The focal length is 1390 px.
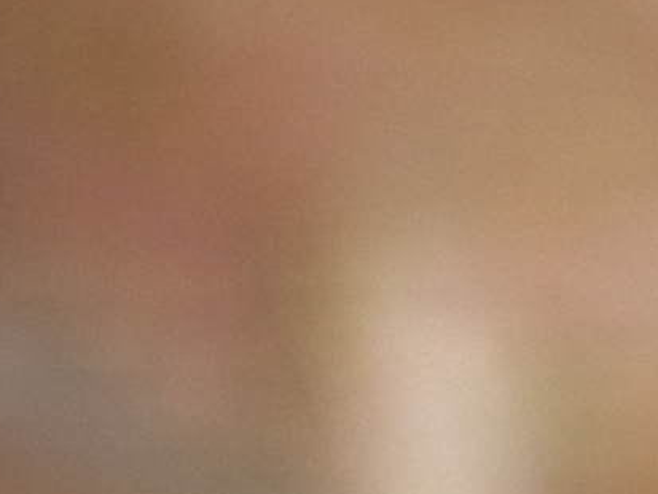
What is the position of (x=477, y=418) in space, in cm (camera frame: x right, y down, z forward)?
(0.5, 0.6, 4.6)

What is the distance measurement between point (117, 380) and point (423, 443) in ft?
0.034

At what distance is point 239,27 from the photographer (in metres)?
0.044

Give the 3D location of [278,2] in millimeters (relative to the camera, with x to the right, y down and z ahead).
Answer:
(-2, -8, 44)

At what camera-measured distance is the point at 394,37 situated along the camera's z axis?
0.044 metres

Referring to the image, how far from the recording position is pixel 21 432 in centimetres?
4.7

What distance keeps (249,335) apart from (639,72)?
0.050ft

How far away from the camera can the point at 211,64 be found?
4.4 centimetres

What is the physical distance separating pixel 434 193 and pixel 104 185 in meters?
0.011

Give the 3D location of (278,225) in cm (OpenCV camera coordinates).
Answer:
(-0.2, -0.1, 4.5)

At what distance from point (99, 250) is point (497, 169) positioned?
0.52 inches

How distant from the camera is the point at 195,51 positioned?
44mm

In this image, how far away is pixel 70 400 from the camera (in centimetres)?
4.7

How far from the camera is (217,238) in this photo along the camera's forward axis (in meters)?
0.045

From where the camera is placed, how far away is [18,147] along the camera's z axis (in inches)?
1.77

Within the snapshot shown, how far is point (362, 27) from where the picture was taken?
4.4 centimetres
